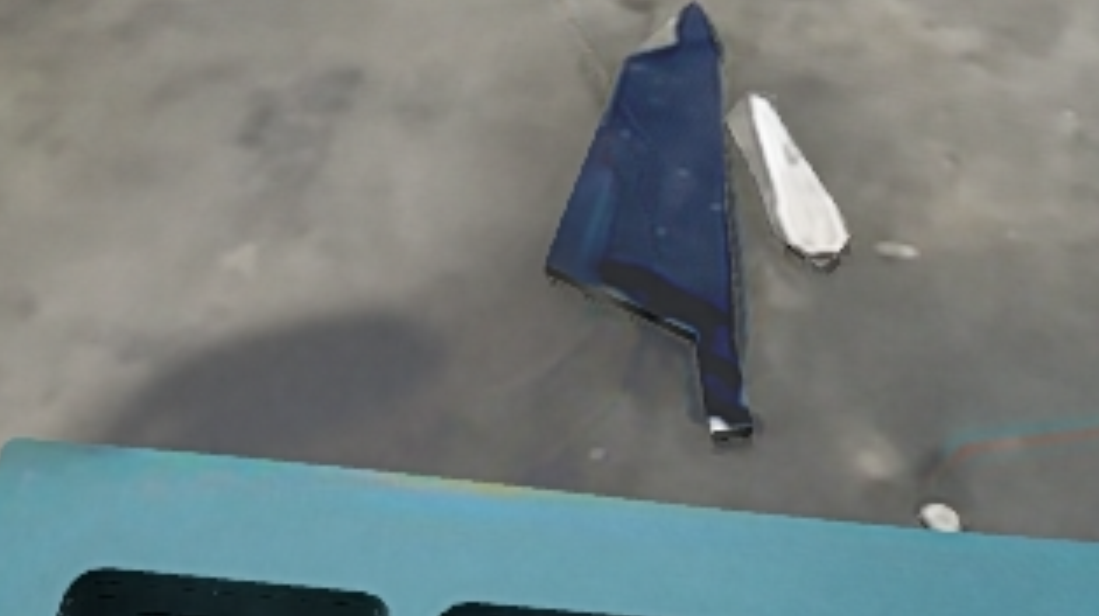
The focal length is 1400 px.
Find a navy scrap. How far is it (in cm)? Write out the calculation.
Pixel: (666, 222)
Endpoints: (556, 230), (727, 216)
Apparent size = sqrt((727 - 556)^2 + (230 - 216)^2) = 172 px
Physical size ≈ 3.8 cm
Distance = focal length * physical size / apparent size = 1400 * 3.8 / 172 = 30.9 cm
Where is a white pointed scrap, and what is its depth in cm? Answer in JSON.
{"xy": [824, 225], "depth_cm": 31.2}
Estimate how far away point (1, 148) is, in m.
0.326
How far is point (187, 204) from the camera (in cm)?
31.5
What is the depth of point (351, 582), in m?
0.169
